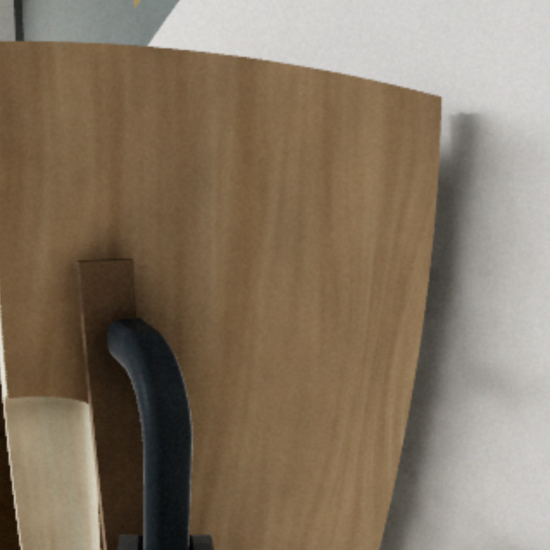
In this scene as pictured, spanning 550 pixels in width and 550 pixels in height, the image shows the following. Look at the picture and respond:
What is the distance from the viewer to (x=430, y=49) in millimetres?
212

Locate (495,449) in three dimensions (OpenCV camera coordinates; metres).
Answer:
(0.079, 0.056, 0.193)

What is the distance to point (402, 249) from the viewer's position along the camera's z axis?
0.625 feet

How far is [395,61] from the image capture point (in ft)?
0.75

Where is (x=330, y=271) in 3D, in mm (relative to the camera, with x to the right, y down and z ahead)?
(16, -1, 177)

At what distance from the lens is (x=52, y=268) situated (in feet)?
0.45

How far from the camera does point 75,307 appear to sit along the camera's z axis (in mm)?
140

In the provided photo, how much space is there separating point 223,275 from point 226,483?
65 mm

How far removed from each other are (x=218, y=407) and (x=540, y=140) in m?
0.13

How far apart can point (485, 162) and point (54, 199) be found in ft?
0.46

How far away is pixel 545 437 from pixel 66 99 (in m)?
0.17

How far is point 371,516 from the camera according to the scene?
0.21 m

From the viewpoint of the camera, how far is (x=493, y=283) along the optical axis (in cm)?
19.5

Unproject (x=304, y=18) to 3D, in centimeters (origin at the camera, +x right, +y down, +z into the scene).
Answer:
(1.9, -12.6, 27.7)

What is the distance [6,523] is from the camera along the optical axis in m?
0.42

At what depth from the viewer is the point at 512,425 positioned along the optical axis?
0.615 feet
